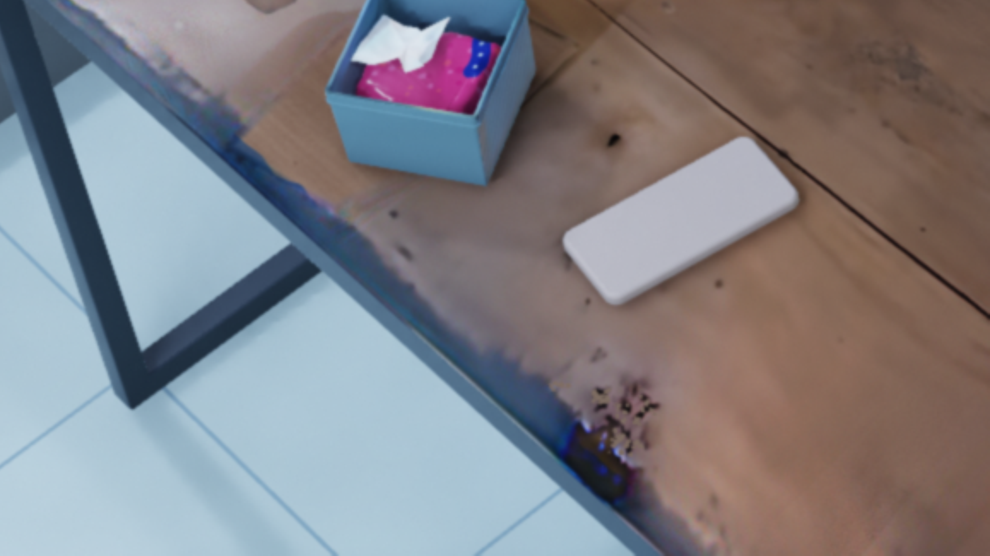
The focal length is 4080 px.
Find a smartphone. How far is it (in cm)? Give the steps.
Position in the image: (676, 218)
Endpoints: (584, 273), (776, 167)
Apparent span = √((776 - 584)² + (273 - 167)²) = 219 px
Real span ≈ 16.2 cm
Distance = focal length · real span / apparent span = 4080 · 16.2 / 219 = 301.8 cm
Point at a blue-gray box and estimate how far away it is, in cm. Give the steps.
Position in the image: (450, 156)
Endpoints: (336, 61), (524, 95)
Apparent span = √((524 - 336)² + (95 - 61)²) = 191 px
Real span ≈ 14.7 cm
Distance = focal length · real span / apparent span = 4080 · 14.7 / 191 = 314.0 cm
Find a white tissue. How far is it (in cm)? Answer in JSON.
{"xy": [377, 45], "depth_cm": 300.1}
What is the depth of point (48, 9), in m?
3.201
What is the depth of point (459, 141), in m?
2.958
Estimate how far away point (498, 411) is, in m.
2.865
